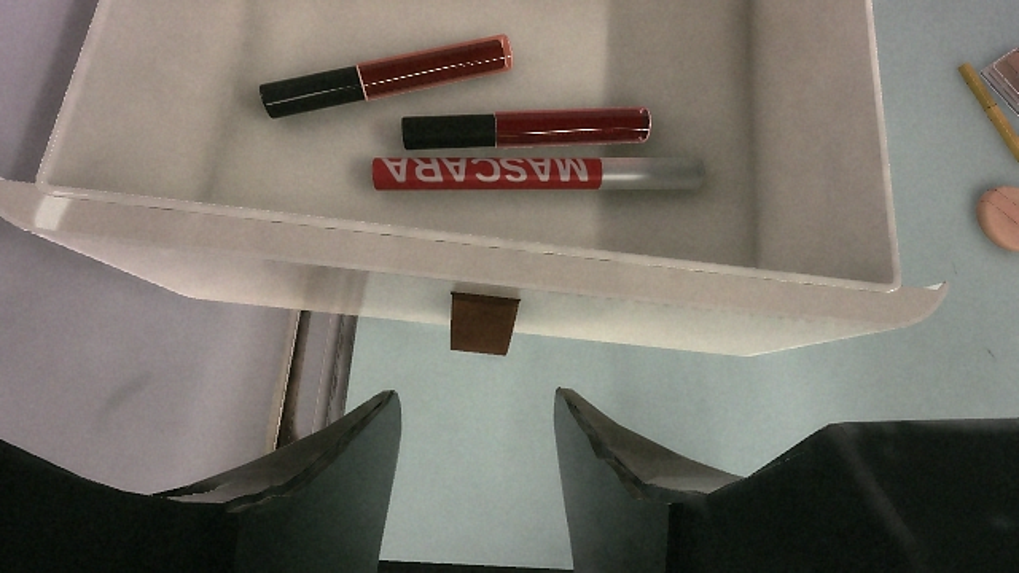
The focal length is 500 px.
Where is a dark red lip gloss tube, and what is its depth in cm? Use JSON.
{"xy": [424, 72], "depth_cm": 20.8}
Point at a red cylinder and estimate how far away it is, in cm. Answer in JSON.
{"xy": [545, 171], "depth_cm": 20.2}
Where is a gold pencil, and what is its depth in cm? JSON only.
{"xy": [1002, 129], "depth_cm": 44.5}
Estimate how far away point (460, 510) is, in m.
0.333
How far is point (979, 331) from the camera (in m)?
0.400
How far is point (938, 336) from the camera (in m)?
0.396
